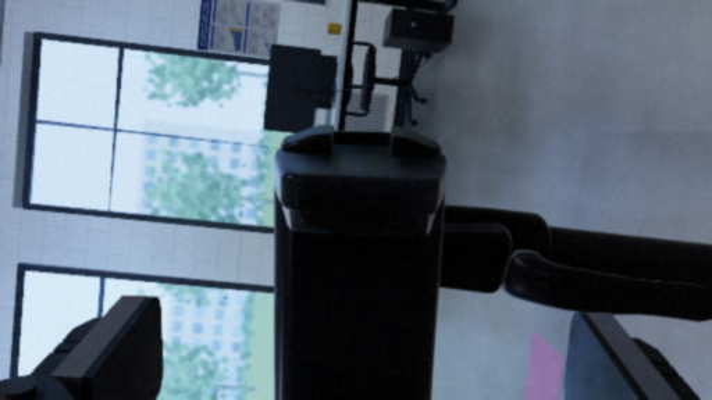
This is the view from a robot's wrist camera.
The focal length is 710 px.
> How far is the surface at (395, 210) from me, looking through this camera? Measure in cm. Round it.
14
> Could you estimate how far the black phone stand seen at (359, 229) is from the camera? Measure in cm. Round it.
14
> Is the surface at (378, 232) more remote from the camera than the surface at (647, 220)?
No
